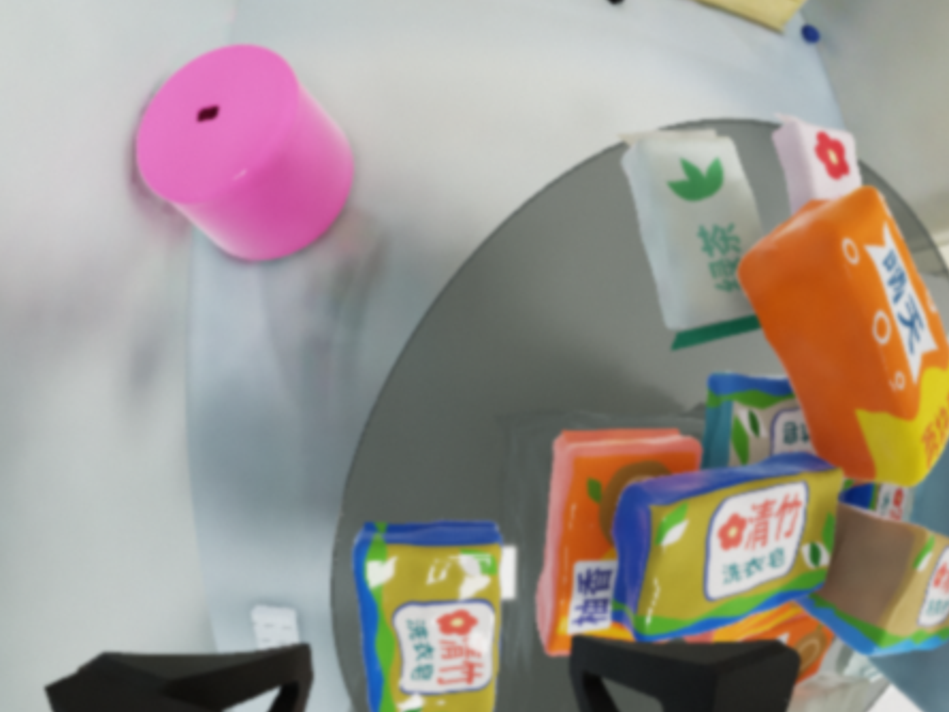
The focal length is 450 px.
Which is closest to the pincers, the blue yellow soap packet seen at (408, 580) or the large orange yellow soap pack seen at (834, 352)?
blue yellow soap packet
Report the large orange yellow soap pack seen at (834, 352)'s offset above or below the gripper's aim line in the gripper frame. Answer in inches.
3.8 up
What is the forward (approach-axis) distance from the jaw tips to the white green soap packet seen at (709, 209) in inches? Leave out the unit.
1.8
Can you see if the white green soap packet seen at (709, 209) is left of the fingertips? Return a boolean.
False
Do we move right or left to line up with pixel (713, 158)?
right
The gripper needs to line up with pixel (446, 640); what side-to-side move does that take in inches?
0.1 right
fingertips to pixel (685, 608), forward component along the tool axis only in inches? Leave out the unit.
1.0
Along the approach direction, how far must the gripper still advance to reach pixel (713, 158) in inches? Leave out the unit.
1.7
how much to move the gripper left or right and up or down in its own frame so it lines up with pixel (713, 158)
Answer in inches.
5.4 right / 7.9 up
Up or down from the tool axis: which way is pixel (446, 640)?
down
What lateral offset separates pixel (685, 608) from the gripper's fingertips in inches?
3.8 right
